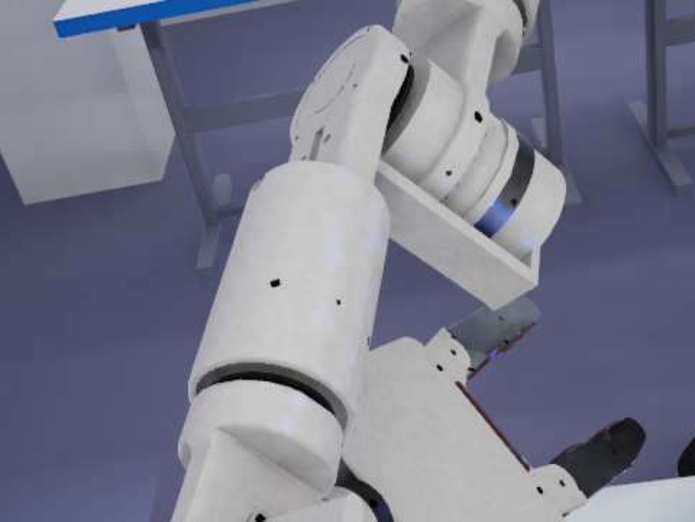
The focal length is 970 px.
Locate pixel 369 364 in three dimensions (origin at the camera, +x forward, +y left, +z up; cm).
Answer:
(56.7, -1.3, -6.1)

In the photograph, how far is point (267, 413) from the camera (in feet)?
1.22

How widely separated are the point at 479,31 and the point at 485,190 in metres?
0.11

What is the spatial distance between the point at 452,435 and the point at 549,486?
3.01 inches

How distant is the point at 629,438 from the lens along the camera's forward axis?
690 mm

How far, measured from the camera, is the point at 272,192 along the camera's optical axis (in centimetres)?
45.4

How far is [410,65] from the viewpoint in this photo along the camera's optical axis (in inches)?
21.52

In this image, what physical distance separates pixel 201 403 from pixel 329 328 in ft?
0.20

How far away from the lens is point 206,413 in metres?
0.38

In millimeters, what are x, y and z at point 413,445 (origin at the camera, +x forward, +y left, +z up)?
(539, -37, -103)

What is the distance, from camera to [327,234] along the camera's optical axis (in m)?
0.43

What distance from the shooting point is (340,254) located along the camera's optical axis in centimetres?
42.9

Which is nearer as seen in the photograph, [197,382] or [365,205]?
[197,382]

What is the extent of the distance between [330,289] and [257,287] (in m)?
0.03

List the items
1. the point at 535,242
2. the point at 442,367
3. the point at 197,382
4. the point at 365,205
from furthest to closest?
the point at 442,367 > the point at 535,242 > the point at 365,205 > the point at 197,382

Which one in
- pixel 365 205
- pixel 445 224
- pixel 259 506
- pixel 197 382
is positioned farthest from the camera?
pixel 445 224

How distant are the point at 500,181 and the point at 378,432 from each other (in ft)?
0.52

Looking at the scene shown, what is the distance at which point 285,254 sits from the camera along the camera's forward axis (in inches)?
16.58

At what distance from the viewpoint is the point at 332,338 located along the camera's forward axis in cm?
40.1

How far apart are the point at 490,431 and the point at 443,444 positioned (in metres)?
0.05

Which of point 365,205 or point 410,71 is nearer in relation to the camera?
point 365,205

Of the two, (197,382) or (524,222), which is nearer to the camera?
(197,382)

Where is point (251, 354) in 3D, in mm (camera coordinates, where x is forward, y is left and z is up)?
(387, 38, -37)
